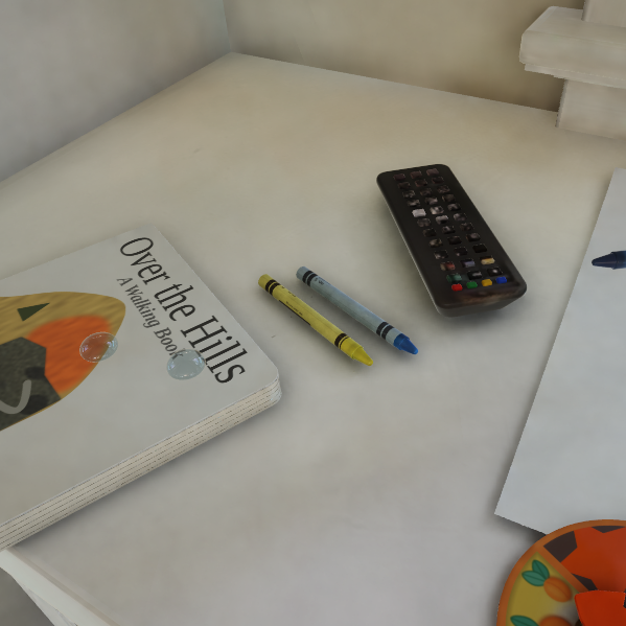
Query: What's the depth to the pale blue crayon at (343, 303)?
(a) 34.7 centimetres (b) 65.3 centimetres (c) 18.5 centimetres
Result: (a)
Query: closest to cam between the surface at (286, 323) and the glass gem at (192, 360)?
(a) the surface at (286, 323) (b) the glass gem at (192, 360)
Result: (b)
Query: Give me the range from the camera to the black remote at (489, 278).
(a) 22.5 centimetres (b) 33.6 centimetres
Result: (b)
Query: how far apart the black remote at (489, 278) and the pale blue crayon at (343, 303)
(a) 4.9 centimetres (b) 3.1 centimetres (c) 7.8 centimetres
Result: (c)
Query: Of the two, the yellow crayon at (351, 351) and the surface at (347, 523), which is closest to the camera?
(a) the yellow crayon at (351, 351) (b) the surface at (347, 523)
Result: (b)
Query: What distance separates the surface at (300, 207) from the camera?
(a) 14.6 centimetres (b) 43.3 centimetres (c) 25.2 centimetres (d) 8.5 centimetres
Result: (b)
